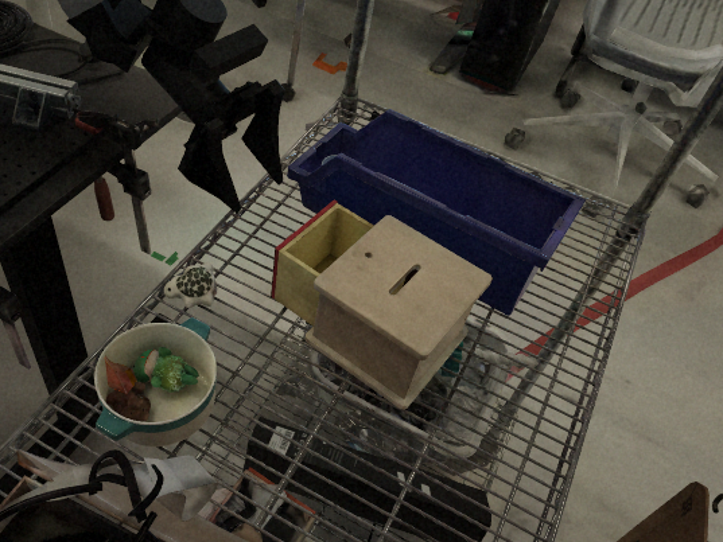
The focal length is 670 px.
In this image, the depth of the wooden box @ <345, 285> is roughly 74 cm.
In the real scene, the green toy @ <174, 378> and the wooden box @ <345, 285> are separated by 21 cm, point to point.
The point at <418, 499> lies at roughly 119 cm from the camera.
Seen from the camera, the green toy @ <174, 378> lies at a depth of 72 cm.
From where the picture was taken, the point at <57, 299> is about 108 cm away.
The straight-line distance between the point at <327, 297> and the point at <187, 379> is 18 cm.
